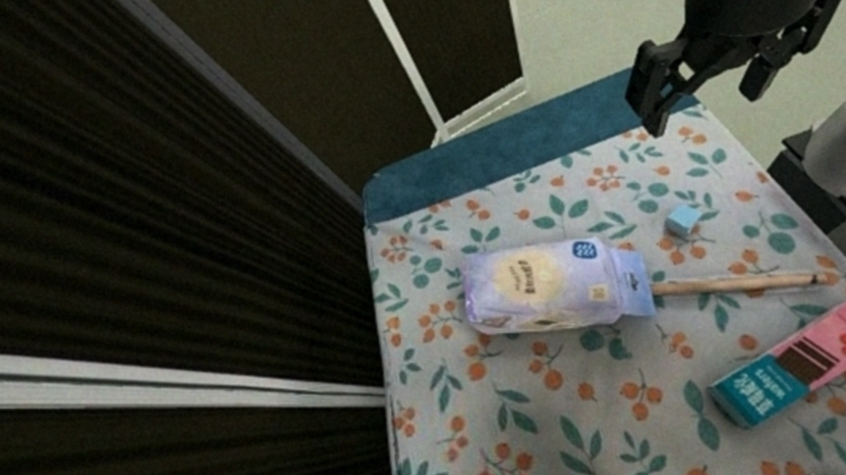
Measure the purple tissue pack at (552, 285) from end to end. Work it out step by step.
Real size ~ 27.9 cm
Edge pixels: (465, 296), (647, 275)
Apparent size = sqrt((647 - 465)**2 + (296 - 275)**2) = 183 px
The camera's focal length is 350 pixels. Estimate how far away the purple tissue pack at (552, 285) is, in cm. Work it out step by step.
Depth = focal length * real size / apparent size = 350 * 27.9 / 183 = 53.4 cm
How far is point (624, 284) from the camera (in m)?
0.533
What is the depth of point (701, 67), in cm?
27.5
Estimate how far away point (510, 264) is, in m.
0.542
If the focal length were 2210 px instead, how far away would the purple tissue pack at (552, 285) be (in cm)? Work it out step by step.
Depth = focal length * real size / apparent size = 2210 * 27.9 / 183 = 336.9 cm
